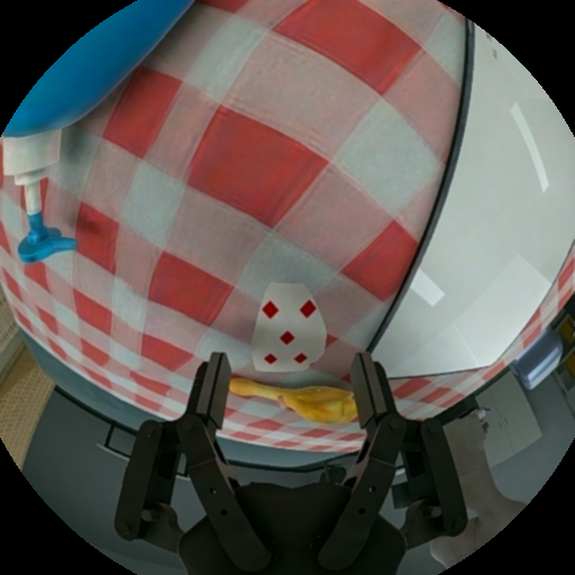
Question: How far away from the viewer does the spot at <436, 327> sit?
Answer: 14.4 cm

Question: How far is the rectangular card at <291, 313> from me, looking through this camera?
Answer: 13.6 cm

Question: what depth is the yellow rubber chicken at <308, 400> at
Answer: 16.7 cm

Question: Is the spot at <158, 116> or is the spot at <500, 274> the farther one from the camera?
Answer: The spot at <500, 274>

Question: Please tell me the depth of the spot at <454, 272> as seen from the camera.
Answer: 11.4 cm

